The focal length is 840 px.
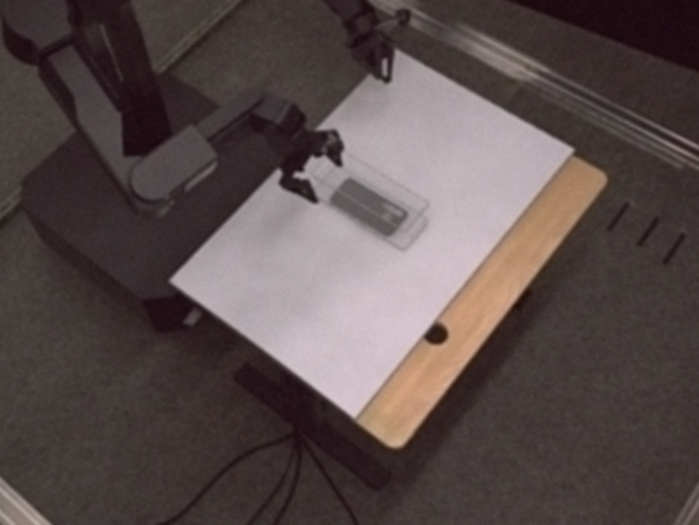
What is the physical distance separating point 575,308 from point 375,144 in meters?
0.853

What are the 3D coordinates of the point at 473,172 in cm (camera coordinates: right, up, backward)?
(27.1, 19.9, -189.7)

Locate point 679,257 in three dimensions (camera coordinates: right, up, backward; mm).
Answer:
(942, 12, -2503)

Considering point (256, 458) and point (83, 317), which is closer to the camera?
point (256, 458)

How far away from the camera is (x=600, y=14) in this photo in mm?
2809

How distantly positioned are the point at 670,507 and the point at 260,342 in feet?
3.842

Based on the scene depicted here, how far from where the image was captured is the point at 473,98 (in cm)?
199.8

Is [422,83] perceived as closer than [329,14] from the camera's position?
Yes

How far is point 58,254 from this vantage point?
8.011 ft

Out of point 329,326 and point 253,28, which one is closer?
point 329,326

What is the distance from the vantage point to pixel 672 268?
2486 millimetres

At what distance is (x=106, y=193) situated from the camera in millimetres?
2305

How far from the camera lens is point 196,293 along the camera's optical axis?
1.748 meters

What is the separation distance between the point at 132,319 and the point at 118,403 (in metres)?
0.258

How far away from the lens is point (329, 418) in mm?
2259

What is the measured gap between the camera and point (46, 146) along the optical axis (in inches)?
106.46

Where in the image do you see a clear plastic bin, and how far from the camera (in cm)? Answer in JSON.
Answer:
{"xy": [384, 210], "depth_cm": 176.2}

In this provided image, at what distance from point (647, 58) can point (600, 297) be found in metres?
0.916
